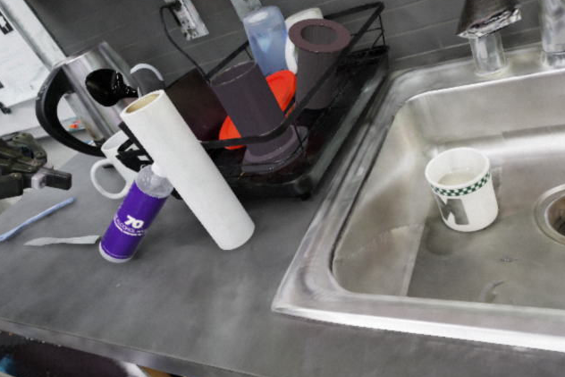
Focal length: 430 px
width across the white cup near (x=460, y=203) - 2.9 inches.
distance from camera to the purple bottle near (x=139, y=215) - 21.4 inches.
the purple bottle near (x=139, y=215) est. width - 1.9 inches.
